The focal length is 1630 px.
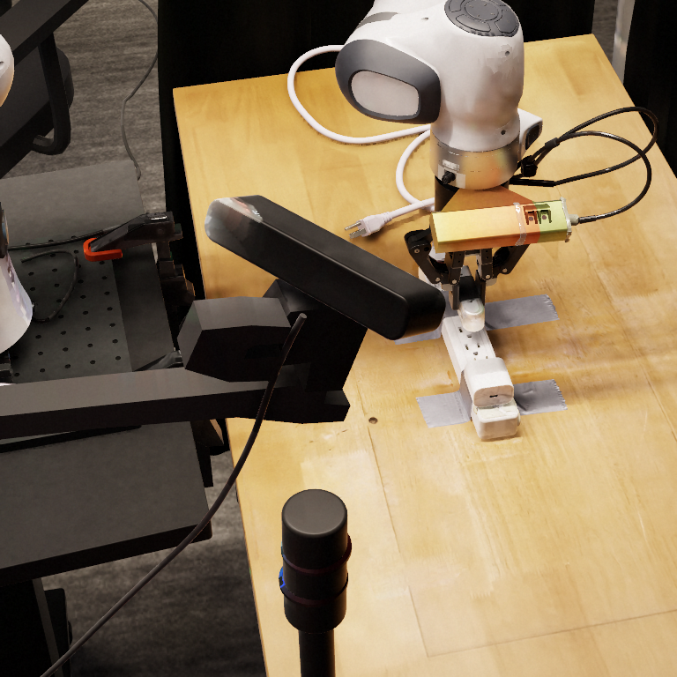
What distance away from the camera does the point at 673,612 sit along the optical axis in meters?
1.504

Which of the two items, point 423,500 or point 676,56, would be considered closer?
point 423,500

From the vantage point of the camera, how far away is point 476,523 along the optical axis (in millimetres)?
1590

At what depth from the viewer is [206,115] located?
6.944 ft

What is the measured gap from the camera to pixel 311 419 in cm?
114.4

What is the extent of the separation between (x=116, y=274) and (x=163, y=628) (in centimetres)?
83.5

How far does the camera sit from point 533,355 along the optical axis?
1.765 meters

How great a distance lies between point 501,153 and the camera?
1.572m

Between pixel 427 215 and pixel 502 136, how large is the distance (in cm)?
39.6

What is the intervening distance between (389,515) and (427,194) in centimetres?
52.1

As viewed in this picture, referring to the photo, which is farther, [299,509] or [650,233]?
[650,233]

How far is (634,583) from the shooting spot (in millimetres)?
1531

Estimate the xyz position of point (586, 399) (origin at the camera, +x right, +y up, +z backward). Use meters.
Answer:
(0.261, -0.064, -1.713)

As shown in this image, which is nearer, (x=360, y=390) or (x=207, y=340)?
(x=207, y=340)

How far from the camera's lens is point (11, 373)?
162.0cm

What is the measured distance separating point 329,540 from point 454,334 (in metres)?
0.734

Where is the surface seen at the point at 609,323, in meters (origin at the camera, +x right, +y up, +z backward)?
(0.300, 0.017, -1.801)
